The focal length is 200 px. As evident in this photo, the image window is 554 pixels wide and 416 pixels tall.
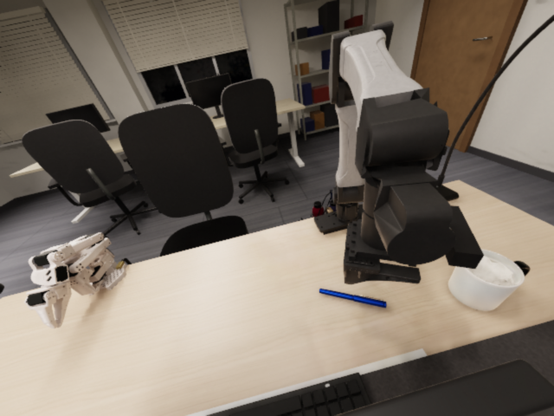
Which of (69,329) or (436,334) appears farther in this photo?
(69,329)

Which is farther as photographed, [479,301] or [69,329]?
[69,329]

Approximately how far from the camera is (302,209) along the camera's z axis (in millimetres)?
1948

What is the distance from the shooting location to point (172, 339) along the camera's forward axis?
1.466ft

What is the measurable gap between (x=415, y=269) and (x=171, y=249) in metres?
1.125

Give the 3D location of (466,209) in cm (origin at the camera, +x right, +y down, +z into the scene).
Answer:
(56.7, 0.4, 59.7)

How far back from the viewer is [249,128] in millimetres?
1720

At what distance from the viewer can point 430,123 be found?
0.187 metres

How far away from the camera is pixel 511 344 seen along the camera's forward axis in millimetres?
335

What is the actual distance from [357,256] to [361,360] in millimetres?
205

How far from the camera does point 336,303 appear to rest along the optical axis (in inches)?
17.52

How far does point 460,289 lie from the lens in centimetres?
39.0

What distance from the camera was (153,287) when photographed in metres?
0.573

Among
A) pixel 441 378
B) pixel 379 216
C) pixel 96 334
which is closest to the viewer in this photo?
pixel 379 216

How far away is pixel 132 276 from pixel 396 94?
783mm

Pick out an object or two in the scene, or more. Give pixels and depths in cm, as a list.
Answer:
- white mug (467,287): 37.3 cm

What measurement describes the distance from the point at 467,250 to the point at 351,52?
308mm

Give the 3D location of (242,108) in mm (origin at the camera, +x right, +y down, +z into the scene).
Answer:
(-274, -794, 1596)
